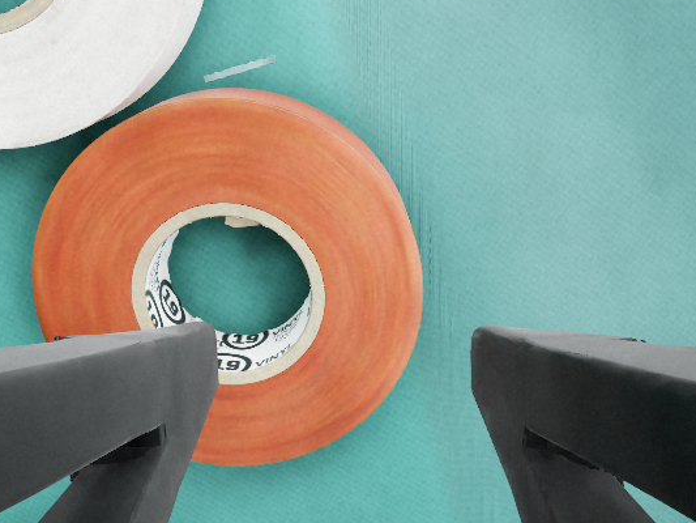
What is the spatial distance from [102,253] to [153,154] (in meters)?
0.022

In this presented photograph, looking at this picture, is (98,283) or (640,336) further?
(640,336)

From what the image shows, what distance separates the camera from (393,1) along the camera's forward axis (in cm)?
16.6

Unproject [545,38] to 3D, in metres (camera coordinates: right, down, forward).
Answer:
(0.043, -0.049, 0.170)

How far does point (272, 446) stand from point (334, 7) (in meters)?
0.089

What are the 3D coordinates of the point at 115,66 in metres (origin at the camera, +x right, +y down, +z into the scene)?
(-0.040, -0.034, 0.133)

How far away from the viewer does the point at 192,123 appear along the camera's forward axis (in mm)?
137

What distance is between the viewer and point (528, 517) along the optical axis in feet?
0.319

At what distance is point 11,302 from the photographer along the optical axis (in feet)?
0.551

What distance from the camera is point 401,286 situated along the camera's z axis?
147 mm

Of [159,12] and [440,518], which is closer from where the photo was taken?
[159,12]

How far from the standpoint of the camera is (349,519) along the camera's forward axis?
0.611ft

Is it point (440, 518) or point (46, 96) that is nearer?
point (46, 96)

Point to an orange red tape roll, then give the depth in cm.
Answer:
(355, 220), 14.3 cm

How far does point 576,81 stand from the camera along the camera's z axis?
0.173 m

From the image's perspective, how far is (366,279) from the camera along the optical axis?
14.6 cm

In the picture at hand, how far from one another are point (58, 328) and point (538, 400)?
0.322ft

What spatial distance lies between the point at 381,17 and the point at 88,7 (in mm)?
62
